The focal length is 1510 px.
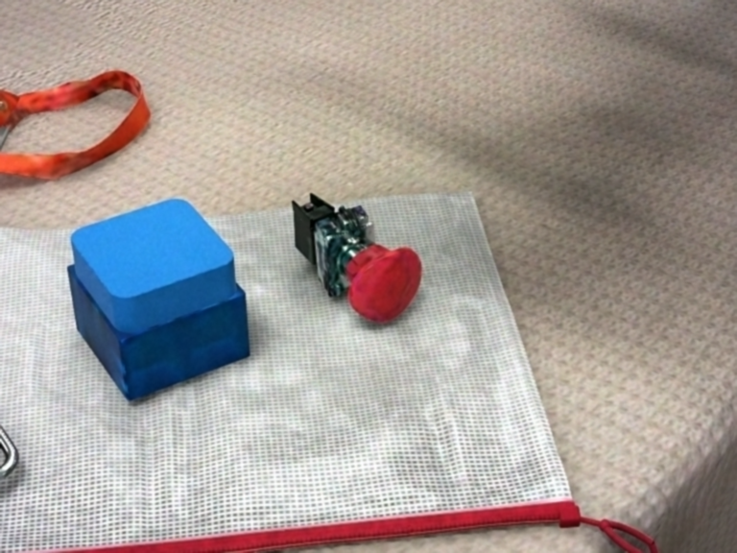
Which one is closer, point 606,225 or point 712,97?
point 606,225

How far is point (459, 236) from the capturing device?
78.8 cm

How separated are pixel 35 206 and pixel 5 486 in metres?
0.219

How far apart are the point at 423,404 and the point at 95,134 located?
0.306 meters

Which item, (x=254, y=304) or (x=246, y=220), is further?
(x=246, y=220)

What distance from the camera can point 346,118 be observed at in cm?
89.6

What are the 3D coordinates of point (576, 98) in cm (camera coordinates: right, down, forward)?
(12.5, -10.7, 91.2)

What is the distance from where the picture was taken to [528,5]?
1.011m

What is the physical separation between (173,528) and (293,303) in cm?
15.7

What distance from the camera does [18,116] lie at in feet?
2.939

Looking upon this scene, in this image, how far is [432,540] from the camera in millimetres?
625

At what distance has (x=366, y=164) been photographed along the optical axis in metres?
0.856

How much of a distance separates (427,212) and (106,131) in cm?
20.8

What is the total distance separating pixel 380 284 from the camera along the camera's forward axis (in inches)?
28.02

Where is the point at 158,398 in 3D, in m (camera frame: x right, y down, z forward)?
(-0.096, 0.056, 0.690)

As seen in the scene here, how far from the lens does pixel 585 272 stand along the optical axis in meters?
0.773

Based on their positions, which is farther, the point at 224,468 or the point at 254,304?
the point at 254,304

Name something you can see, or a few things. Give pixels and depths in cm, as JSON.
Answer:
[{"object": "blue box", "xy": [185, 289], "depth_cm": 66.8}, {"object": "orange lanyard", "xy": [64, 92], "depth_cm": 90.8}, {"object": "red push button switch", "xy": [346, 232], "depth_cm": 73.2}]
